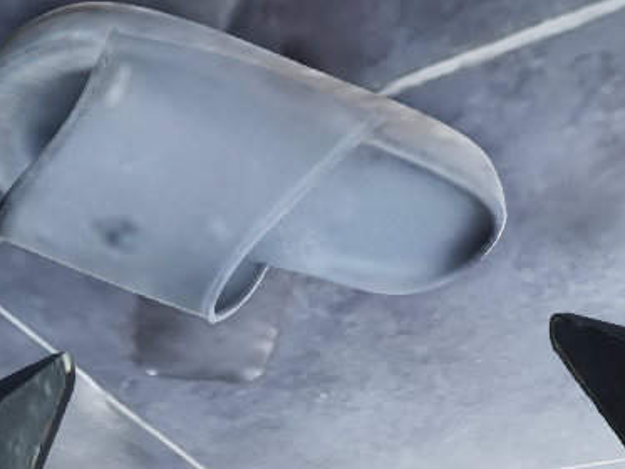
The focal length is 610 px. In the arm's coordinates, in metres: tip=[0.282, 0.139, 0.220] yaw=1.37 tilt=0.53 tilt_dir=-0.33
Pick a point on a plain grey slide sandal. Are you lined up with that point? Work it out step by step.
Plain grey slide sandal: pixel (265, 168)
Spot straight below the gripper: (303, 20)
Offset right in the picture: about -0.014 m
Offset up in the picture: about -0.030 m
Picture right, in the arm's axes = (cos(yaw), sin(yaw)) = (cos(1.37), sin(1.37)) = (0.199, 0.980)
Picture up, in the arm's axes = (-sin(yaw), cos(yaw)) = (-0.980, 0.199)
Move = offset right * picture right + offset up * picture up = -0.014 * (0.199, 0.980) + (-0.030) * (-0.980, 0.199) = (0.027, -0.020) m
Target = tip + move = (0.282, 0.139) + (0.027, -0.020) = (0.309, 0.119) m
Length of the move = sqrt(0.027^2 + (-0.020)^2) = 0.034 m
Lined up (within 0.02 m)? 0.034 >= 0.02, so no
